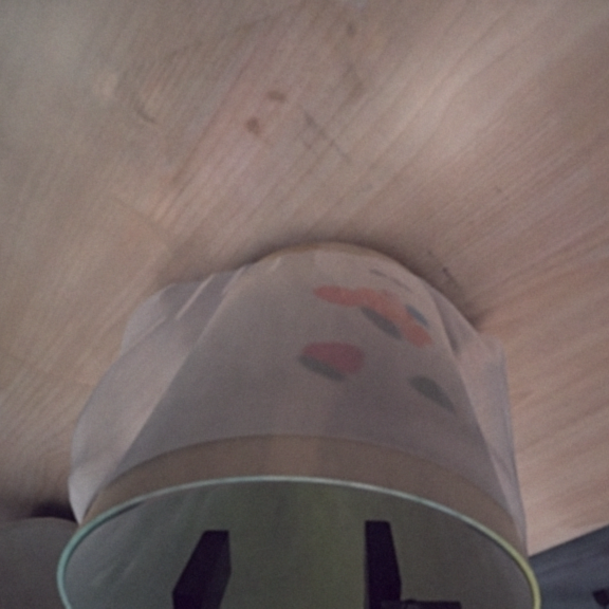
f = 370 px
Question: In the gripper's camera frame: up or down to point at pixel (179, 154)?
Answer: Up

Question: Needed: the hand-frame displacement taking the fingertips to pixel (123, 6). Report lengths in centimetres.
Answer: Left 6.8 cm, up 17.2 cm and forward 6.6 cm

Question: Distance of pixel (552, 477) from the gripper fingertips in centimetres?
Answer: 25.1 cm

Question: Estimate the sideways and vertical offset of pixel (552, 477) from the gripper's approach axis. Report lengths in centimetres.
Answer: Right 17.1 cm and down 9.3 cm

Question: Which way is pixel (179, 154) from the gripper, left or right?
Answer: Left

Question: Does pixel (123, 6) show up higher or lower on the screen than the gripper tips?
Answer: Higher

